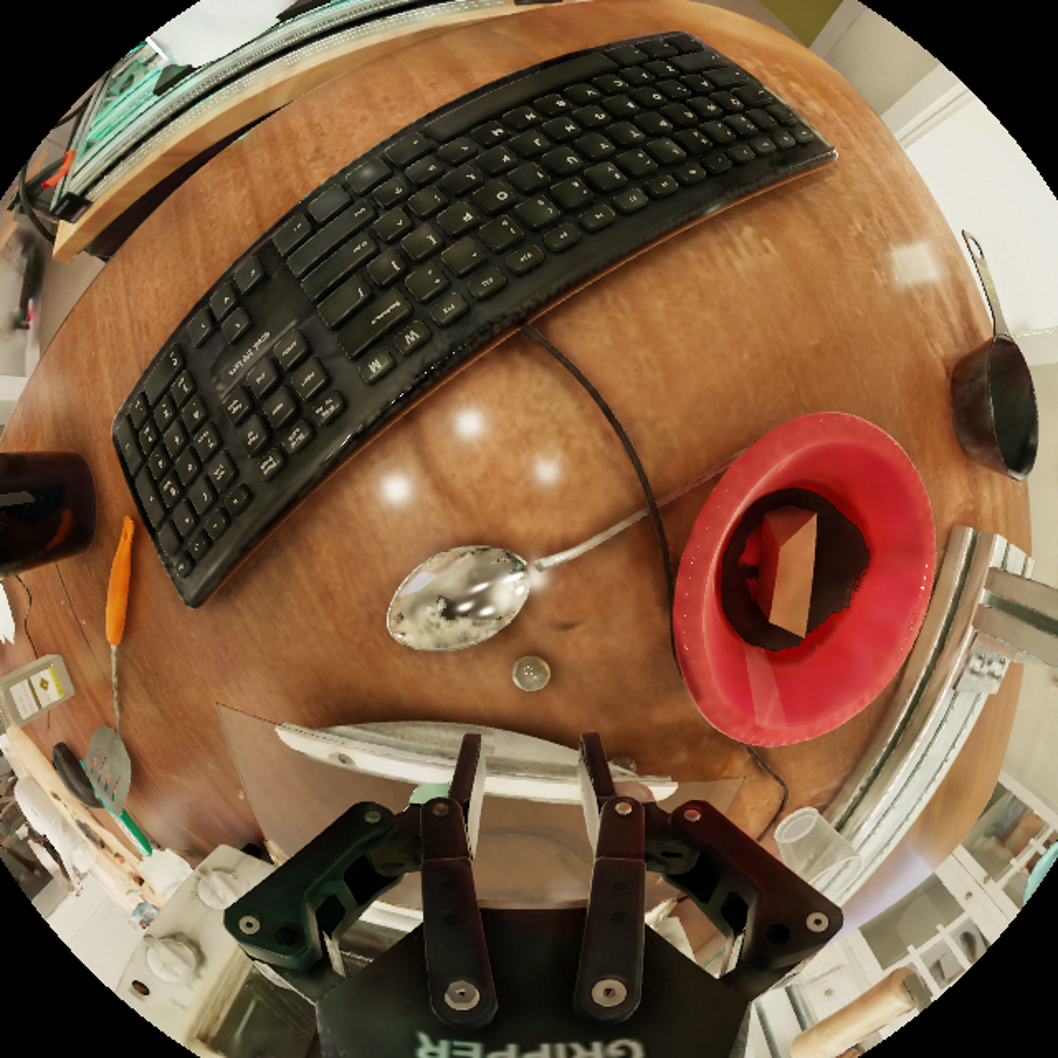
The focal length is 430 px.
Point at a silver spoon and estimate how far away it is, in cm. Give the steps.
Pixel: (467, 584)
Edges: (390, 632), (525, 565)
Size in the image = sqrt((525 - 390)^2 + (632 - 565)^2) = 151 px
Real size ≈ 6.8 cm
Distance from the camera = focal length * real size / size in the image = 430 * 6.8 / 151 = 19.4 cm
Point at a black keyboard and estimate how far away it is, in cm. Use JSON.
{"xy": [509, 147], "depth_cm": 14.5}
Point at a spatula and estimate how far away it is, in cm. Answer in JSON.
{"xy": [113, 752], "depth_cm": 21.7}
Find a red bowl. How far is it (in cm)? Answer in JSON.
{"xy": [865, 476], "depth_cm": 14.9}
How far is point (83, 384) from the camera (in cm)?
18.0
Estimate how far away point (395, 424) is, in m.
0.18
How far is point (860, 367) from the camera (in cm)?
17.4
